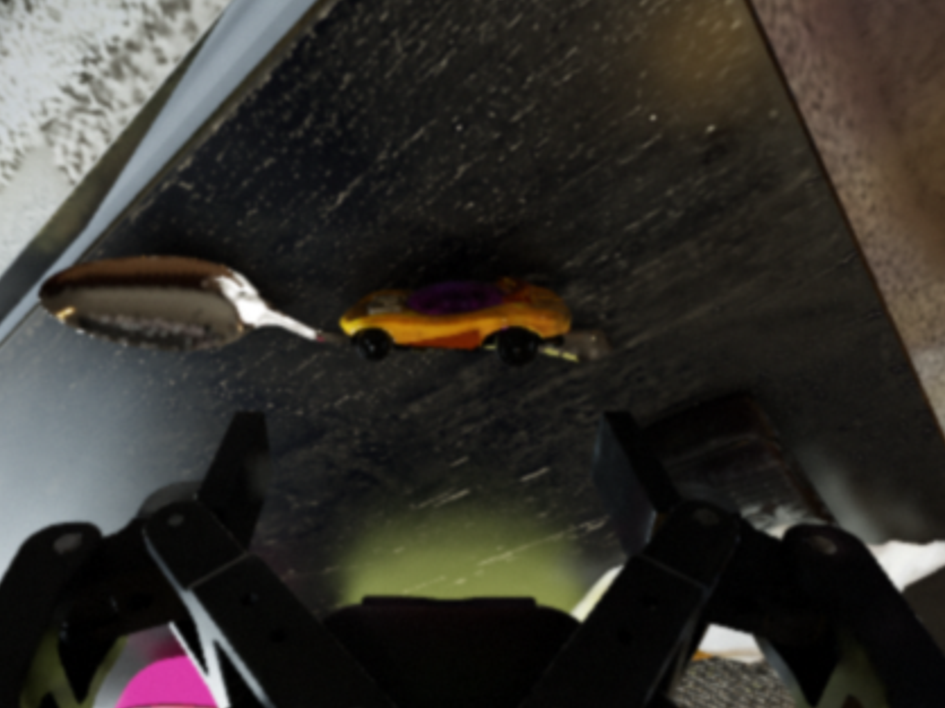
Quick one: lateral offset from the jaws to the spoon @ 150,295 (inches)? 3.7 inches to the left
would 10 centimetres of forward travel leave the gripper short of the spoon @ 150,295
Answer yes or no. No
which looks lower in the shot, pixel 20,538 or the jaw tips Pixel 20,538
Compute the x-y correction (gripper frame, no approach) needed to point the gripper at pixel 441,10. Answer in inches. 0.1 inches to the right, 4.0 inches up
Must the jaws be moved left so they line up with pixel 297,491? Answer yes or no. Yes
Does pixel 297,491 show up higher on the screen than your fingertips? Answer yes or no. No
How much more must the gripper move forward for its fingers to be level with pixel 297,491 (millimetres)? 93 millimetres
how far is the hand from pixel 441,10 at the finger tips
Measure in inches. 4.1 inches
